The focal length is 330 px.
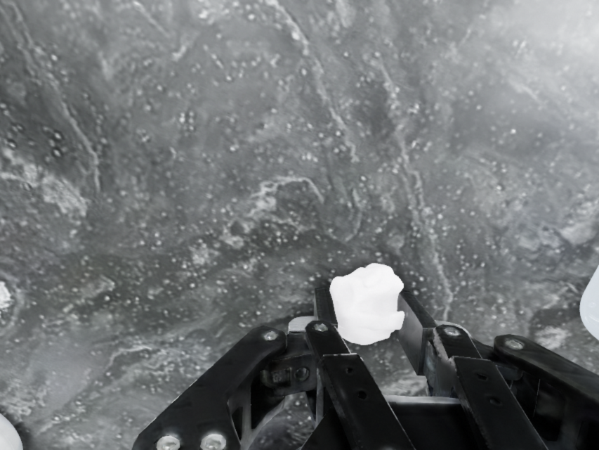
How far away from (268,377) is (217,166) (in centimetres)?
8.9

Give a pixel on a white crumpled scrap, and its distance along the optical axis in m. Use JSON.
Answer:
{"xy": [352, 301], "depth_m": 0.150}

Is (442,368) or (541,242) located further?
(541,242)

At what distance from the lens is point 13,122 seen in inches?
5.57

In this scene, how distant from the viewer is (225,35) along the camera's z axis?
13.3cm

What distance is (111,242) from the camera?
0.158 meters

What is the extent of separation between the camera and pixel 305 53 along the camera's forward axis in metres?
0.135

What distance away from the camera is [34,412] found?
0.187 metres

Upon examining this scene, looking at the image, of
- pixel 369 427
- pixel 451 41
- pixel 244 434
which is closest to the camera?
pixel 369 427

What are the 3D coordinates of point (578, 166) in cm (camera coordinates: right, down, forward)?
(12.0, -2.5, 14.9)

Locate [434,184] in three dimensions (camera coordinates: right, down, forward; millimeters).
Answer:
(60, -18, 151)

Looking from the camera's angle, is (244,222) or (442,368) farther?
(244,222)

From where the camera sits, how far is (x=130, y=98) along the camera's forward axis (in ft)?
0.457

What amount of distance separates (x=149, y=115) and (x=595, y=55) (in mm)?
183

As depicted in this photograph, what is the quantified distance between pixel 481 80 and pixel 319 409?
13.8 centimetres

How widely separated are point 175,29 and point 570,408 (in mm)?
185

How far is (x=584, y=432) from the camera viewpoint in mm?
99

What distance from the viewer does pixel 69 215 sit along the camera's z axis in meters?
0.154
